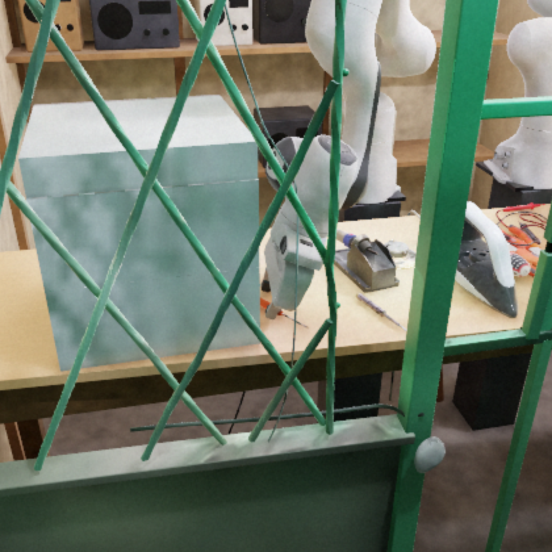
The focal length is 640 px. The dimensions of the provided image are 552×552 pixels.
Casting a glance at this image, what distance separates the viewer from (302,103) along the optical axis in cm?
265.4

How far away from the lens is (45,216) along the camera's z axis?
2.705ft

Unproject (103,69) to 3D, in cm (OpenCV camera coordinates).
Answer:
(-65.1, -77.9, 242.2)

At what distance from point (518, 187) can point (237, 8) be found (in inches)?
46.78

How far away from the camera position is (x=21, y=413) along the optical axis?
0.968m

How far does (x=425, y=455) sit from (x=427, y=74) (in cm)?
215.1

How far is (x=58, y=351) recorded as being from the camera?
36.22 inches

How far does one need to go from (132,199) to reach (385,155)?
0.804m

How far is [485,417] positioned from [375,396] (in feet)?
1.296

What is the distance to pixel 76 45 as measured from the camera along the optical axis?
2165 millimetres

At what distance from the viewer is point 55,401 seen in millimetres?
972

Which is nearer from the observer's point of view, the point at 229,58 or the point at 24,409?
the point at 24,409

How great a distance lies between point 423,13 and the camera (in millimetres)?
2593

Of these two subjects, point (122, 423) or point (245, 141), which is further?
point (122, 423)

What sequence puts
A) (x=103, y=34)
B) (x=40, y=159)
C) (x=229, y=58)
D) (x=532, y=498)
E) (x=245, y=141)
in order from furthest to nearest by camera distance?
1. (x=229, y=58)
2. (x=103, y=34)
3. (x=532, y=498)
4. (x=245, y=141)
5. (x=40, y=159)

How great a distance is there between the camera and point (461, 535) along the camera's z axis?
1.624 metres

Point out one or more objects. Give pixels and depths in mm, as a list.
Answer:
- grey soldering iron stand [376, 268]: 1139 mm

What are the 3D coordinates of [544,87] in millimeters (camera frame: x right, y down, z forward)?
(625, -438, 1506)
